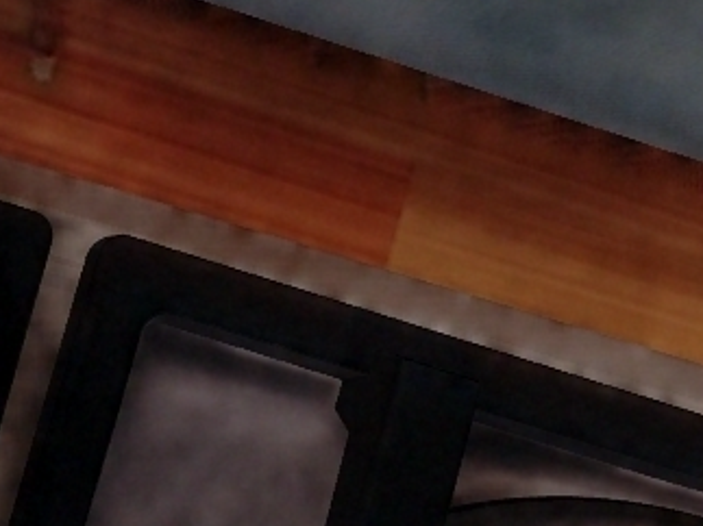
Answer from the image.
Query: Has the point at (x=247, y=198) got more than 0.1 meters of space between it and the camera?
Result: yes
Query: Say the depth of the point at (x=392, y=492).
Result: 0.191 meters
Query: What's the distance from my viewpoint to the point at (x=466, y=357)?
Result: 0.203 meters
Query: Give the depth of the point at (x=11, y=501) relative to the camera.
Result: 0.201 meters
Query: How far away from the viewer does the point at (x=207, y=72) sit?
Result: 0.221 meters
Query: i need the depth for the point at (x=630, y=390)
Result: 0.218 meters
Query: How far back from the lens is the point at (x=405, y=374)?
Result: 0.192 meters
